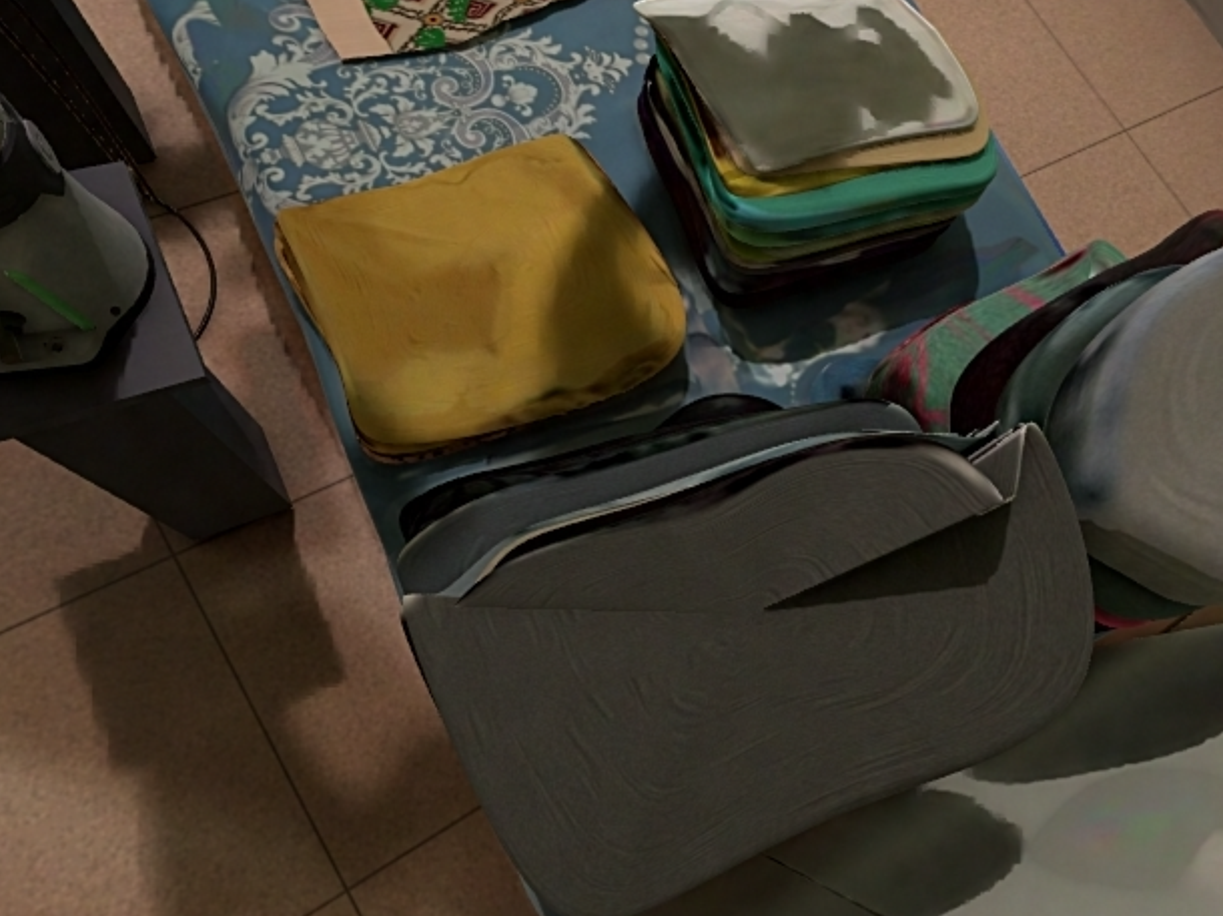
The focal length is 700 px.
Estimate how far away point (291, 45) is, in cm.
70.0
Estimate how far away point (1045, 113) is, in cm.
152.8
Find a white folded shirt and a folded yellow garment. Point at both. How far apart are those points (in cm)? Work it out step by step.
White folded shirt: pixel (891, 69), depth ≈ 68.3 cm
Folded yellow garment: pixel (460, 343), depth ≈ 62.0 cm
Gap across the image ≈ 49.1 cm
Depth gap = 68.3 - 62.0 = 6.3 cm
Total distance = sqrt(gap across the image^2 + depth gap^2) = sqrt(49.1^2 + 6.3^2) = 49.5 cm
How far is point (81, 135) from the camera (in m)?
1.006
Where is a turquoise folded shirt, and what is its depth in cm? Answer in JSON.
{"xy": [829, 217], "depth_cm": 62.8}
